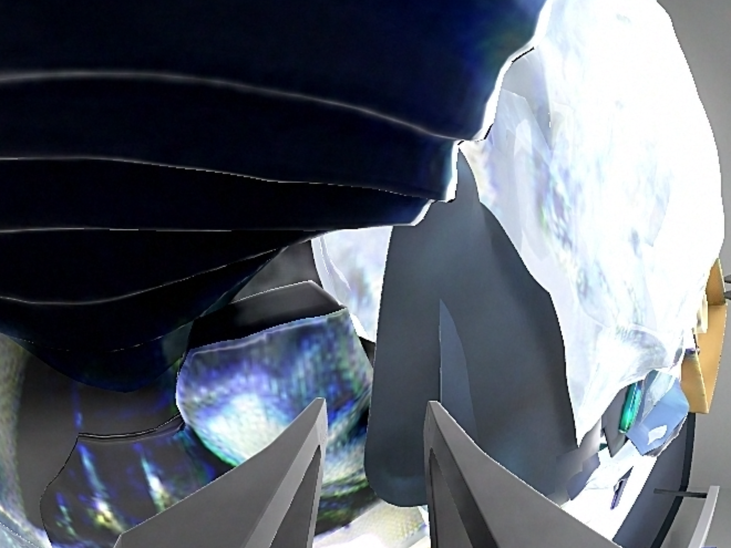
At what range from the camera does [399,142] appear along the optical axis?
0.063 meters

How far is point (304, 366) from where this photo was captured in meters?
0.112

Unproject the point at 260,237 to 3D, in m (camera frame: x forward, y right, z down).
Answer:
(0.093, -0.029, -0.010)

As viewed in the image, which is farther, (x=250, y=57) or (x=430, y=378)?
(x=430, y=378)

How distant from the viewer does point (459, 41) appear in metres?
0.041

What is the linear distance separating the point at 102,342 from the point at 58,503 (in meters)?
0.072

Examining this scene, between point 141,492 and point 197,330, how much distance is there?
70 millimetres

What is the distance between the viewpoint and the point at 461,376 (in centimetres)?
12.8

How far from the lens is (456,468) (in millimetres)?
63

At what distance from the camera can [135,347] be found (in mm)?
103

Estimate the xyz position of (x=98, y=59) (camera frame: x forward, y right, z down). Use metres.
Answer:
(0.031, -0.037, -0.029)

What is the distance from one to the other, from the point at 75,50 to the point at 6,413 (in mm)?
136

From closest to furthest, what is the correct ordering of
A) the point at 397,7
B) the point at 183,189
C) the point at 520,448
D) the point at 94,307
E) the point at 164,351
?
the point at 397,7 < the point at 183,189 < the point at 94,307 < the point at 164,351 < the point at 520,448

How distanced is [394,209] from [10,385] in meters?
0.154

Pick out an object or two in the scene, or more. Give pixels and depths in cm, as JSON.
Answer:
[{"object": "dark green faceted spindle", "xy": [628, 409], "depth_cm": 20.7}]

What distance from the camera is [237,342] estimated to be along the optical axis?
0.100 m

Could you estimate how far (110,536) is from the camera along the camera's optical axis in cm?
8.1

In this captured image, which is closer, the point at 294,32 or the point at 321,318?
the point at 294,32
